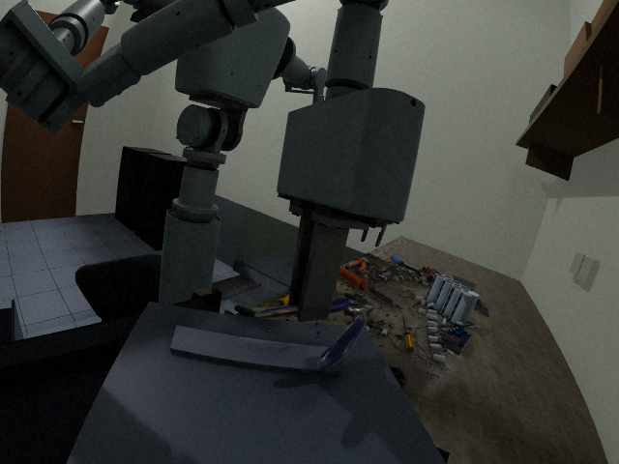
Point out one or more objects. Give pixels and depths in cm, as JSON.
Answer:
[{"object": "white capacitor bank", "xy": [449, 291], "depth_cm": 74.7}, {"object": "circuit board", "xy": [453, 337], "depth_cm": 56.4}, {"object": "orange soldering iron", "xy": [363, 282], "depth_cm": 79.4}]

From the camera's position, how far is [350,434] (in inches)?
7.23

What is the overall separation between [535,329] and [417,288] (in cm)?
46.9

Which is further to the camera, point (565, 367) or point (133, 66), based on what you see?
point (565, 367)

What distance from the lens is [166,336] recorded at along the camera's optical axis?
239mm

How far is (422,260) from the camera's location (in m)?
1.30

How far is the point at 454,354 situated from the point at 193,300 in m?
0.54

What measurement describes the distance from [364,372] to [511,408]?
0.40 meters

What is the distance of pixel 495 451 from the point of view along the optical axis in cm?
29.1

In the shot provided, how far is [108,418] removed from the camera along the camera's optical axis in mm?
137

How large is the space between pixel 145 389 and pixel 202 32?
286 millimetres

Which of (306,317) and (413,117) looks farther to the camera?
(306,317)

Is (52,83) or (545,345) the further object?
(545,345)

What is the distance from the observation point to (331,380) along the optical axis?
0.792 ft

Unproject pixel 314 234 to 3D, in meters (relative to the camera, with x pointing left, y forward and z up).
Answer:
(-0.004, 0.236, -0.002)

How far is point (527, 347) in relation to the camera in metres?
0.63

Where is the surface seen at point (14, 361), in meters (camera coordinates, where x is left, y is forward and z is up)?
(0.252, 0.143, -0.110)

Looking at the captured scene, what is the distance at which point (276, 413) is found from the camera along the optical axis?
0.19 meters
